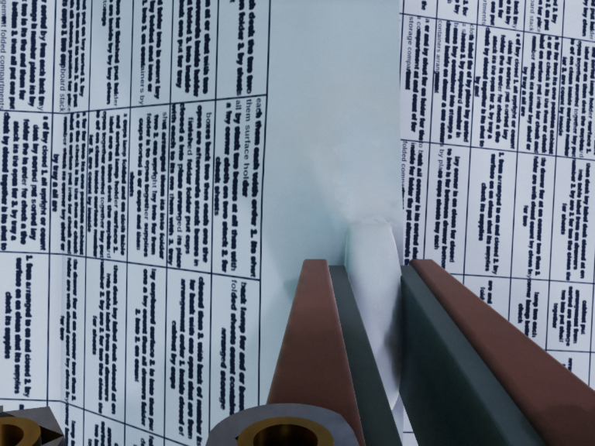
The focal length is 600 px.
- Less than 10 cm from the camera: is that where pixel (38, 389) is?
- no
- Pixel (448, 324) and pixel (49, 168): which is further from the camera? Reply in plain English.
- Probably pixel (49, 168).
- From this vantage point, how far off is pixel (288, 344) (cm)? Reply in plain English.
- 6.5 cm from the camera.
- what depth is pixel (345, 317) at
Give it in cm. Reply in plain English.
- About 7.7 cm.
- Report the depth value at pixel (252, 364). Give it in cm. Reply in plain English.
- Roughly 13.5 cm from the viewpoint.
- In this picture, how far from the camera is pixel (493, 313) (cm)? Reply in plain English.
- Looks like 7.5 cm.
